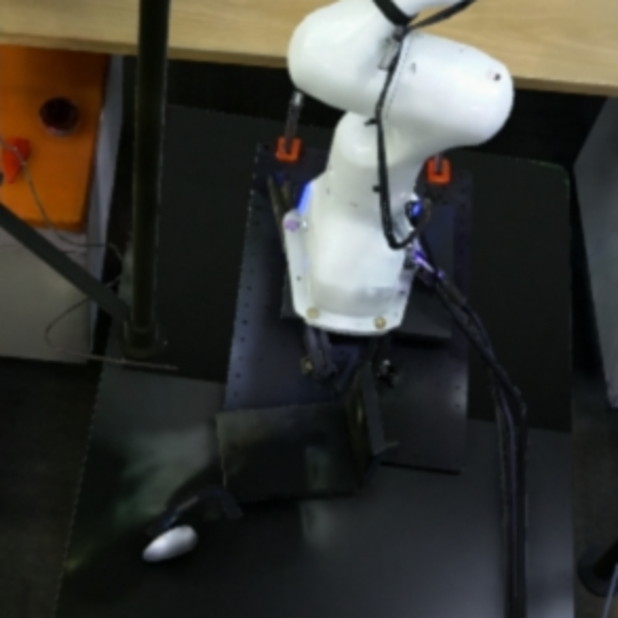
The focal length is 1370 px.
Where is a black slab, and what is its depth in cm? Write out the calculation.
Position in the image: (313, 450)
Edge pixels: (221, 452), (381, 422)
Span in pixels = √((381 − 221)² + (452 − 422)²) = 163 px
Actual span ≈ 20.1 cm
Distance = focal length × actual span / span in pixels = 1370 × 20.1 / 163 = 168.9 cm
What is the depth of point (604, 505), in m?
2.506
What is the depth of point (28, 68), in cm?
222.5
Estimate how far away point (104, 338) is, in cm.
255.9
